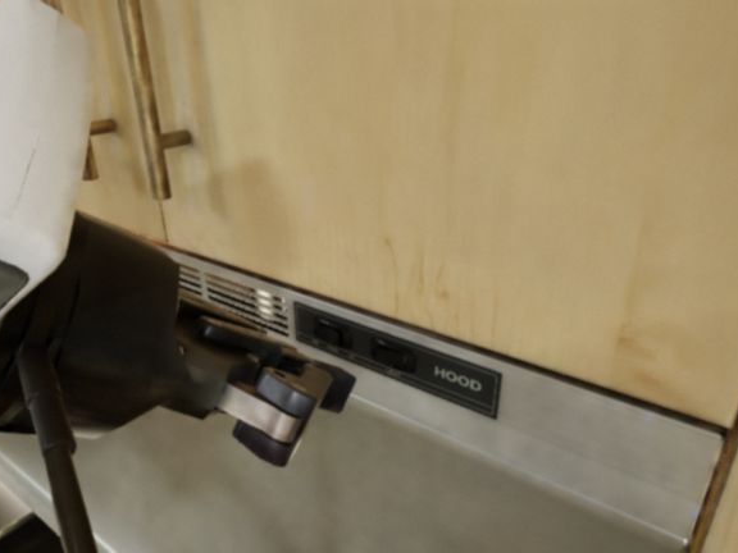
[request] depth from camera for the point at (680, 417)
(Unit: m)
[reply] 0.245
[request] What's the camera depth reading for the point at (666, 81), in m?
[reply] 0.204
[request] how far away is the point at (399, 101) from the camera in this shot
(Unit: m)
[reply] 0.270
